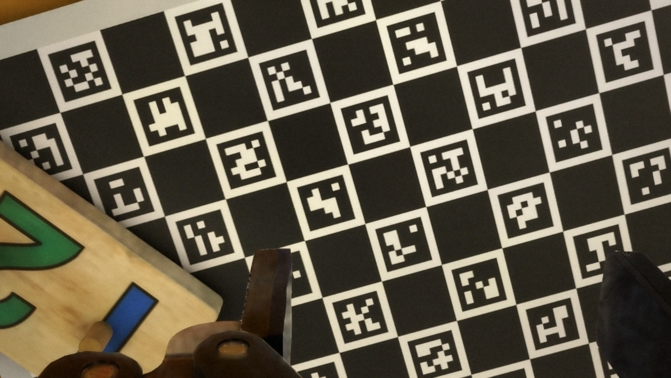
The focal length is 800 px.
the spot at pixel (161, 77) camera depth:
241mm
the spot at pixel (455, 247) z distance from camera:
254mm
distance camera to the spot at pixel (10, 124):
243mm
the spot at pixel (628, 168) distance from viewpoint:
249mm
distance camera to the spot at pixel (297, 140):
246mm
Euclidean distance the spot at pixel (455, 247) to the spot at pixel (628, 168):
59mm
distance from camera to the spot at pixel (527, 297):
259mm
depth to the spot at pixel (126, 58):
239mm
